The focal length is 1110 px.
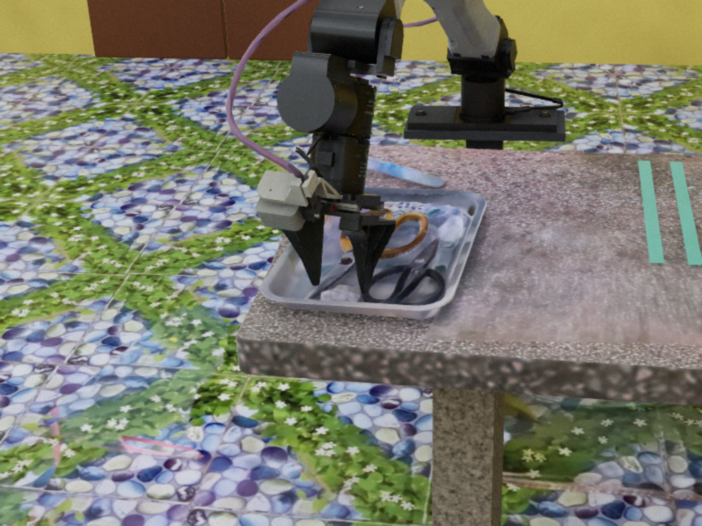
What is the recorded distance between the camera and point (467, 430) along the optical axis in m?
1.253

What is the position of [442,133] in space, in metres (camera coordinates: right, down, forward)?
(0.129, -0.182, 1.564)

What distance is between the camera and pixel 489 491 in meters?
1.282

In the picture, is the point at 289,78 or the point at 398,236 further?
the point at 398,236

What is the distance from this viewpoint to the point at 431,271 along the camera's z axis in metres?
1.179

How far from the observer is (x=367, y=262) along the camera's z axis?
1115 mm

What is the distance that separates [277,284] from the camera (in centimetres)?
115.9

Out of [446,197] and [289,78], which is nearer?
[289,78]

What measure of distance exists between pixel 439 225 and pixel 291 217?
1.083 ft

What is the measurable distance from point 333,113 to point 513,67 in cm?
62.0

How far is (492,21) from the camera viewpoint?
4.768 feet

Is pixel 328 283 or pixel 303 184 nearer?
pixel 303 184

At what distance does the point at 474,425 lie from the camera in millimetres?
1248

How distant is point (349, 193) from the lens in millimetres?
1072

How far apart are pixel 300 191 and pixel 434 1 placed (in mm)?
454

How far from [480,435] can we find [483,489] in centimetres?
7.4

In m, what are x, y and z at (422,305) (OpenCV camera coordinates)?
(0.070, 0.041, 1.084)

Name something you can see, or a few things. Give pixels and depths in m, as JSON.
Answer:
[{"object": "mint-green strip", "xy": [681, 183], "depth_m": 1.379}, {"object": "black scissors", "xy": [398, 294], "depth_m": 1.138}, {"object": "long pale blue strip", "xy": [397, 169], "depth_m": 1.430}]
